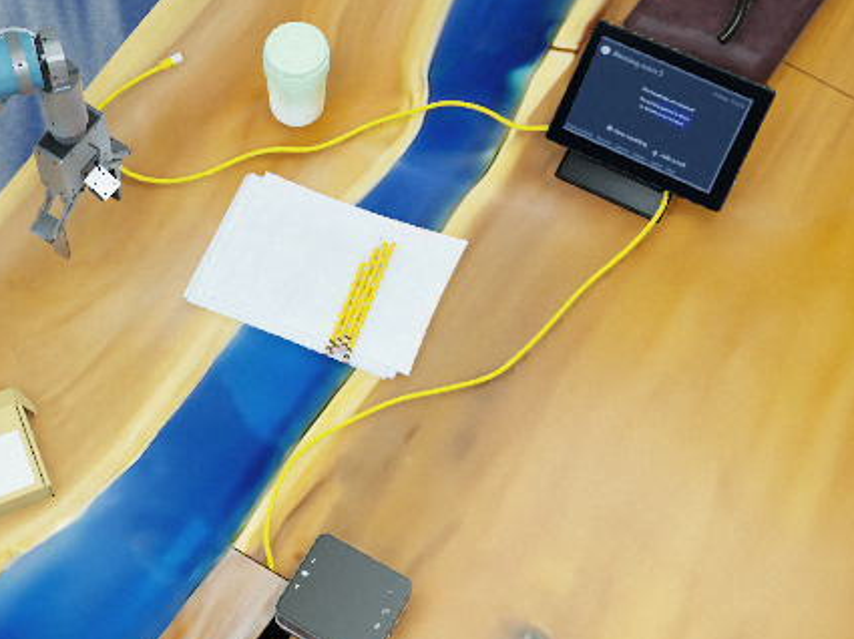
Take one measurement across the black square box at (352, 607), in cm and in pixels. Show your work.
Physical span ≈ 13.7 cm
Opposite edges: (293, 572), (393, 632)
Apparent span = √((393 − 293)² + (632 − 572)²) = 117 px
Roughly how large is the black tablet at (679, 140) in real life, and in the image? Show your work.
Physical span ≈ 25.1 cm
Opposite edges: (566, 89), (741, 168)
Apparent span = √((741 − 566)² + (168 − 89)²) = 192 px
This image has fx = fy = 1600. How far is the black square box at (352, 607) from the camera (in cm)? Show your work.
Distance = focal length × physical span ÷ apparent span = 1600 × 13.7 ÷ 117 = 187.4 cm
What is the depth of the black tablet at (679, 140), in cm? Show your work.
Distance = focal length × physical span ÷ apparent span = 1600 × 25.1 ÷ 192 = 209.2 cm
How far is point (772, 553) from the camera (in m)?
1.957
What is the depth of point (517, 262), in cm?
215.2
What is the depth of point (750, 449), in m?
2.020
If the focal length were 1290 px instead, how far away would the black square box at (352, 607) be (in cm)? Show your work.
Distance = focal length × physical span ÷ apparent span = 1290 × 13.7 ÷ 117 = 151.1 cm
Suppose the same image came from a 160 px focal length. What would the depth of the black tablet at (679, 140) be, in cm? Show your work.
Distance = focal length × physical span ÷ apparent span = 160 × 25.1 ÷ 192 = 20.9 cm
